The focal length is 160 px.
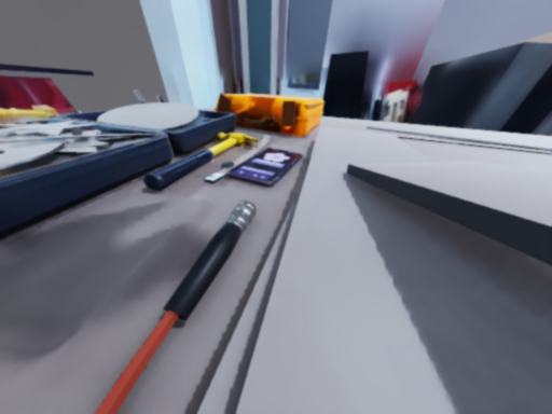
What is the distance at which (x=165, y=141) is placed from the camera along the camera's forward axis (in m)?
0.281

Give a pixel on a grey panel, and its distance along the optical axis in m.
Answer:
[515,215], 0.063 m

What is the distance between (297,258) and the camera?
0.101 meters

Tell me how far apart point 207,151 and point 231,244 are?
0.773 feet

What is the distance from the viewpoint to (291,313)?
7.6 cm

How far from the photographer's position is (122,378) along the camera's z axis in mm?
73

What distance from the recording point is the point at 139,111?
1.470 ft

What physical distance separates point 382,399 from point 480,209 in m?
0.086

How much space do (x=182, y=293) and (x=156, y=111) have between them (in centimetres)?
55.0

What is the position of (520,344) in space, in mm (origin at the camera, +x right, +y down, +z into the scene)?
(104, 59, 70)

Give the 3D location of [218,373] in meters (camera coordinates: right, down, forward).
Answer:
(-0.024, 0.069, 0.068)

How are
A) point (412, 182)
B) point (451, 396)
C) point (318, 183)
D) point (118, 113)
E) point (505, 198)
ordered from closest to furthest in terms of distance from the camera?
point (451, 396), point (505, 198), point (412, 182), point (318, 183), point (118, 113)

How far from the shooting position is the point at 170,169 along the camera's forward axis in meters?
0.235

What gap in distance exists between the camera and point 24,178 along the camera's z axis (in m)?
0.149

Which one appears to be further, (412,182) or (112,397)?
(412,182)

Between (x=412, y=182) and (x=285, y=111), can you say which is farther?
(x=285, y=111)

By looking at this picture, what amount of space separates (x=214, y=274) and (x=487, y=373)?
0.138m

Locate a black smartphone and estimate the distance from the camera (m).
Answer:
(268, 168), 0.286 m

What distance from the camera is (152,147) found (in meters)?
0.259

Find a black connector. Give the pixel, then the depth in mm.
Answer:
(201, 277), 110 mm
